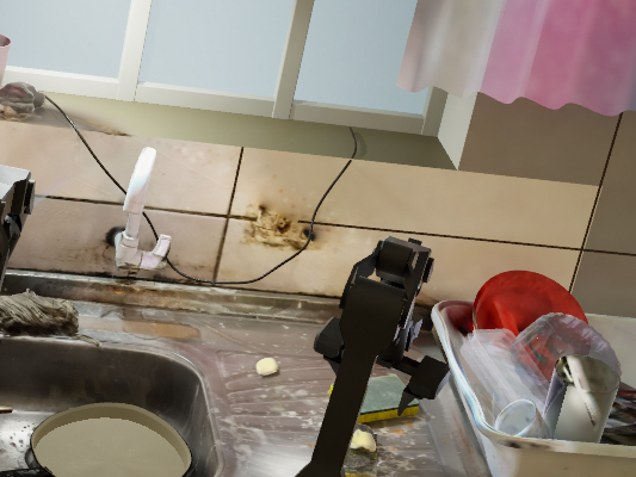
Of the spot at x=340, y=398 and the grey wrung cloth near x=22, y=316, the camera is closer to the spot at x=340, y=398.
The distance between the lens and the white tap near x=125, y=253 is 2.83 m.
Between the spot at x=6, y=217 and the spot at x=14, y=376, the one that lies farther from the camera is the spot at x=14, y=376.
